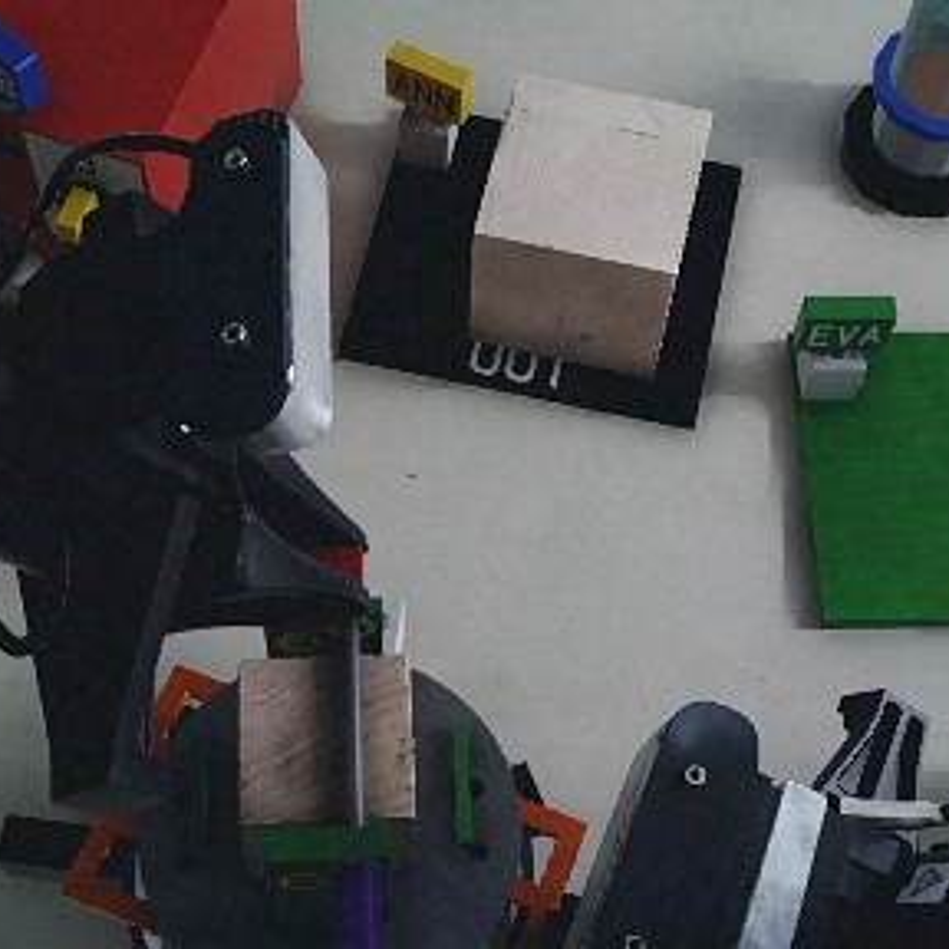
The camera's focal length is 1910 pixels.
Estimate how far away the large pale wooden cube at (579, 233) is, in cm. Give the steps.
Physical size ≈ 11.0 cm
Edge pixels: (552, 359), (611, 92)
Size in the image = sqrt((611 - 552)^2 + (359 - 92)^2) = 273 px
Distance from the camera = focal length * physical size / size in the image = 1910 * 11.0 / 273 = 77.0 cm
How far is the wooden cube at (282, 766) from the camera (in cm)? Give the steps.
Physical size ≈ 2.9 cm
Edge pixels: (237, 766), (341, 766)
Size in the image = 341 - 237 = 104 px
Distance from the camera = focal length * physical size / size in the image = 1910 * 2.9 / 104 = 53.3 cm
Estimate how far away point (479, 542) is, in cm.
75.6
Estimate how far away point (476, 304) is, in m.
0.765
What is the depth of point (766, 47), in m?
0.883
